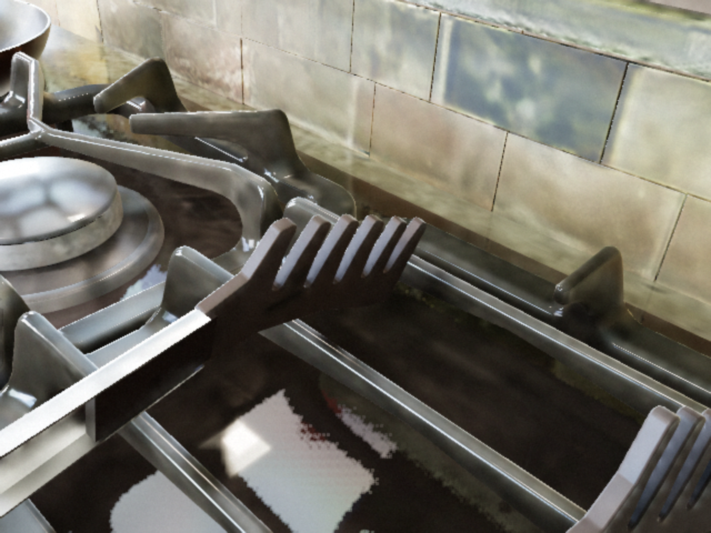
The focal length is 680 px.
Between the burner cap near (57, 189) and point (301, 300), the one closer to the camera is point (301, 300).
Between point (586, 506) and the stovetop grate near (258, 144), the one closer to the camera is point (586, 506).
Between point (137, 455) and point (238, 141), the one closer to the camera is point (137, 455).
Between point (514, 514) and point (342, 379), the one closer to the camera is point (342, 379).
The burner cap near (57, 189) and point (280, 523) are 7.3 inches apart.
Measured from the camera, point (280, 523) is 7.9 inches away.
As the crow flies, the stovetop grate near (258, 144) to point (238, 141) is 0.4 inches.
